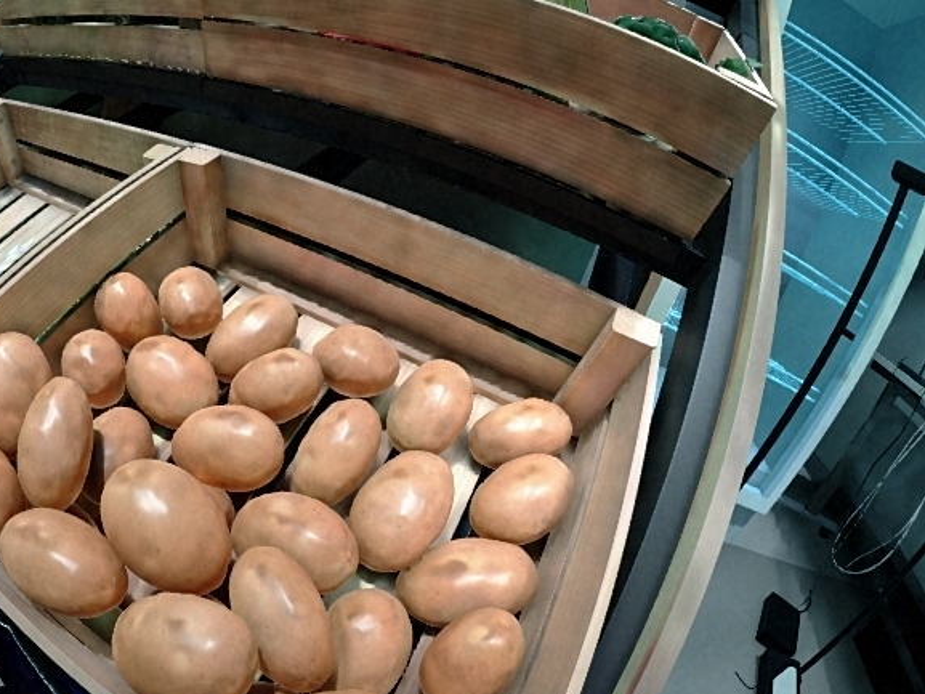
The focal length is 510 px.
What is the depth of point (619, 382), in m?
0.366
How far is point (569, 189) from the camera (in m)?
0.333
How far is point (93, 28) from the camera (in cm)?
37.2
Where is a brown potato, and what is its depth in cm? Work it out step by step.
Position in the image: (218, 462)
Edges: (227, 405), (227, 492)
Span in the image = 492 - 405 = 87 px
True span ≈ 6.0 cm
Distance = focal length × true span / span in the image = 510 × 6.0 / 87 = 35.2 cm
